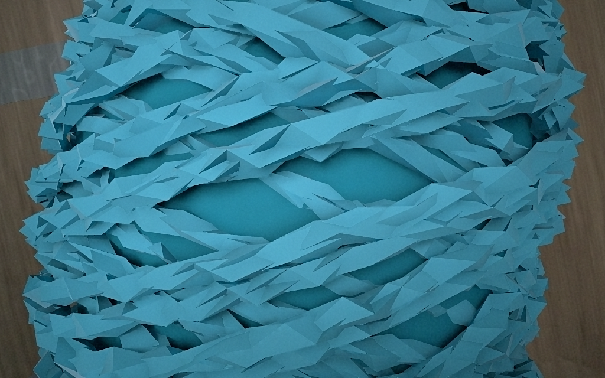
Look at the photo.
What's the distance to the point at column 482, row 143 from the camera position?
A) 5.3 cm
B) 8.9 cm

A) 5.3 cm

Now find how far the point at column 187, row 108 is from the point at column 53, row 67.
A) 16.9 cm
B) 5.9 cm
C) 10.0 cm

A) 16.9 cm

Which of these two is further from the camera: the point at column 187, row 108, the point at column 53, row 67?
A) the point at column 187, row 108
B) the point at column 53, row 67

B) the point at column 53, row 67

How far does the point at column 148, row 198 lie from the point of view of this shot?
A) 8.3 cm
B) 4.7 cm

B) 4.7 cm

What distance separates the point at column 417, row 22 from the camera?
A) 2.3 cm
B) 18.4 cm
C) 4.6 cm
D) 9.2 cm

C) 4.6 cm

